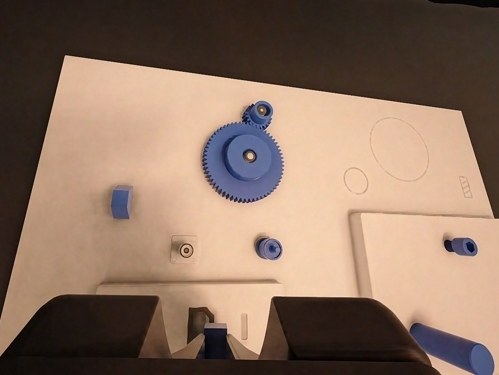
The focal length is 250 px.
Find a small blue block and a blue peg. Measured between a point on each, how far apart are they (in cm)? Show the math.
Small blue block: pixel (118, 197), depth ≈ 14.9 cm
Blue peg: pixel (468, 361), depth ≈ 13.9 cm
Difference across the image ≈ 21.3 cm
Depth difference = 14.9 - 13.9 = 1.0 cm
Straight-line distance = sqrt(difference across the image^2 + depth difference^2) = sqrt(21.3^2 + 1.0^2) = 21.3 cm
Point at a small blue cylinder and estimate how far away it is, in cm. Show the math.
Pixel: (267, 245)
Opposite edges: (255, 247), (282, 250)
Span in the image = sqrt((282 - 255)^2 + (250 - 247)^2) = 27 px
Real span ≈ 1.9 cm
Depth = focal length * real span / span in the image = 250 * 1.9 / 27 = 17.6 cm
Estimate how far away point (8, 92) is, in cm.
18.7
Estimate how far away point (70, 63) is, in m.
0.20
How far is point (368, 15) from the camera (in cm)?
28.8
